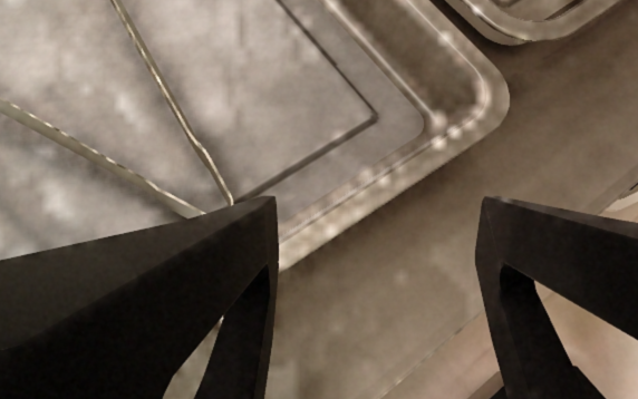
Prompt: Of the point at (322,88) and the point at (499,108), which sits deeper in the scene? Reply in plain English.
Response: It would be the point at (322,88).

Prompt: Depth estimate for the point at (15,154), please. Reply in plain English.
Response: Roughly 0.287 m from the viewpoint.

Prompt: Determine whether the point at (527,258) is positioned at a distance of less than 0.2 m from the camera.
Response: Yes

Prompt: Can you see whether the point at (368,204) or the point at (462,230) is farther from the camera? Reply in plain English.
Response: It's the point at (462,230).

